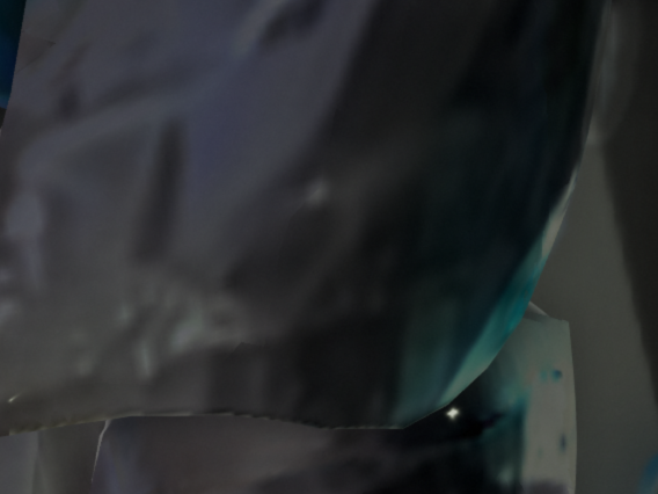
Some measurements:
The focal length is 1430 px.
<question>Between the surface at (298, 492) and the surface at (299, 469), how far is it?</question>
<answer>It comes to 0.5 cm.</answer>
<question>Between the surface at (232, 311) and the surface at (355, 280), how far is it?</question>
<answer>It comes to 1.8 cm.</answer>
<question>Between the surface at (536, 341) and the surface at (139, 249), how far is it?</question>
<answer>It comes to 8.8 cm.</answer>
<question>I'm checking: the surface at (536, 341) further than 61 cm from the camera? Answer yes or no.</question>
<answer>No.</answer>
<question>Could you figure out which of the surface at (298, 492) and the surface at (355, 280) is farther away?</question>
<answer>The surface at (298, 492), it's more distant.</answer>
